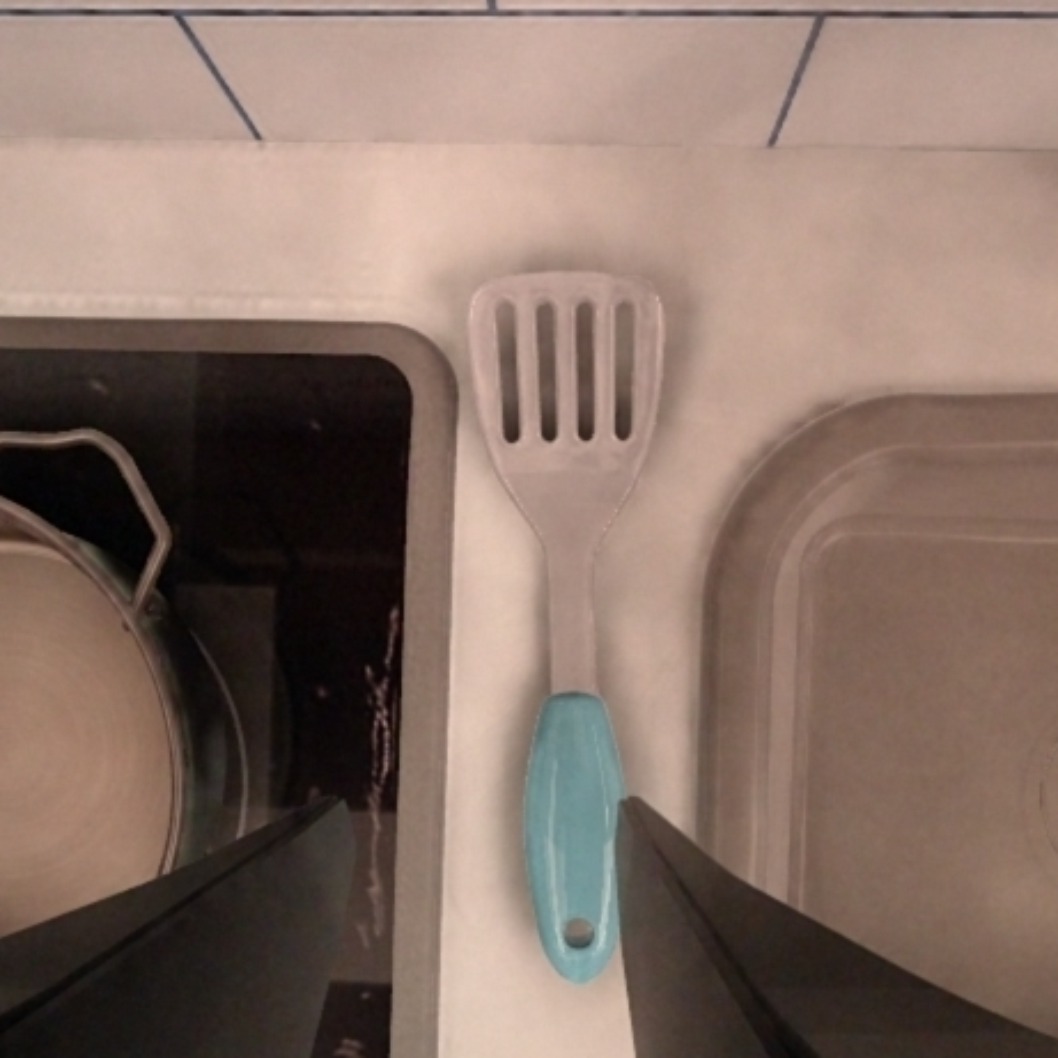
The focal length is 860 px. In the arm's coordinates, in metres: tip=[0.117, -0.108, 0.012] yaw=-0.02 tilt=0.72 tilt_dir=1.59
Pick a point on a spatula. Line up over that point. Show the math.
Spatula: pixel (563, 772)
Where the gripper would land: (515, 753)
Error right in the picture ≈ 0.009 m
Error up in the picture ≈ -0.002 m
Picture right, in the arm's axes = (cos(yaw), sin(yaw)) = (cos(-0.02), sin(-0.02)) = (1.000, -0.020)
Picture up, in the arm's axes = (-sin(yaw), cos(yaw)) = (0.020, 1.000)
Move = error right × picture right + error up × picture up = 0.009 × (1.000, -0.020) + (-0.002) × (0.020, 1.000) = (0.009, -0.002) m
New position = tip + move = (0.117, -0.108) + (0.009, -0.002) = (0.126, -0.110) m
Length of the move = √(0.009² + (-0.002)²) = 0.009 m
Lined up to begin with (within 0.02 m)? 0.009 < 0.02, so yes
